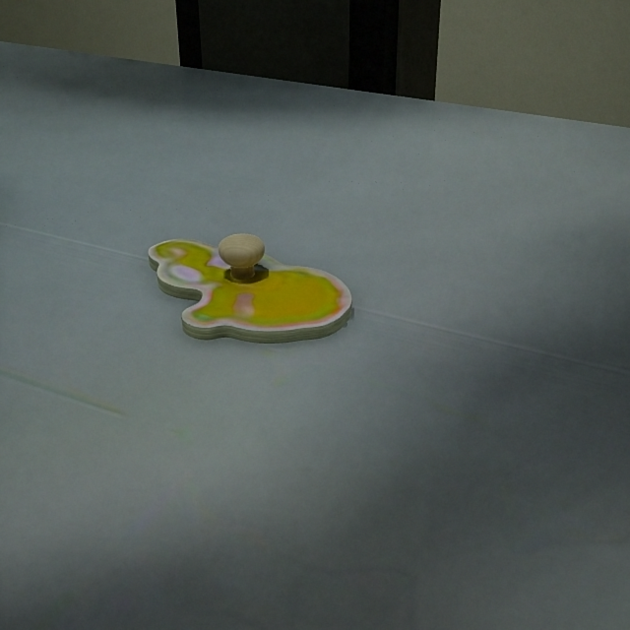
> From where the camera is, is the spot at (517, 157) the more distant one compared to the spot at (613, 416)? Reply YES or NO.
YES
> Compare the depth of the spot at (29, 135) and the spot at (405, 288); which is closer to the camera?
the spot at (405, 288)
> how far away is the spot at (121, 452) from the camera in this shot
It's 201 mm away.
